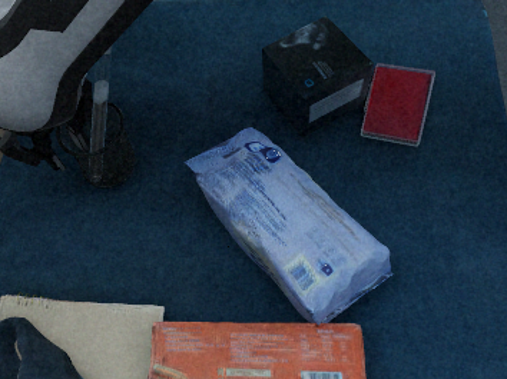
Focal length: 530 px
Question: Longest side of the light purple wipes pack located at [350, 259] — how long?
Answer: about 239 millimetres

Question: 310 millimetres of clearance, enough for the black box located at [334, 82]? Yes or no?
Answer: yes

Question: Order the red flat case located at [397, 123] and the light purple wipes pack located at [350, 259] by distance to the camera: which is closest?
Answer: the light purple wipes pack

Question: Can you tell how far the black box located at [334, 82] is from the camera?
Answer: about 675 millimetres

